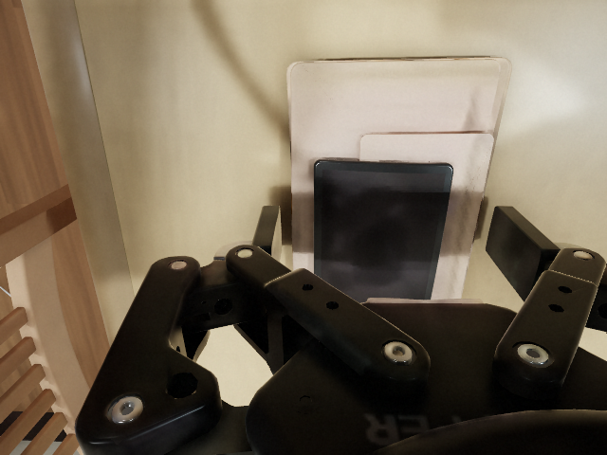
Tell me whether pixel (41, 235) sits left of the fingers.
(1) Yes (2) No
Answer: (1)
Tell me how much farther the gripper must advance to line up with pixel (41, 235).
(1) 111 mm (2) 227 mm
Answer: (2)
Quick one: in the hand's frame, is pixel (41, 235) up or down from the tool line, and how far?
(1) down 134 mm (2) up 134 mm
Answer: (1)
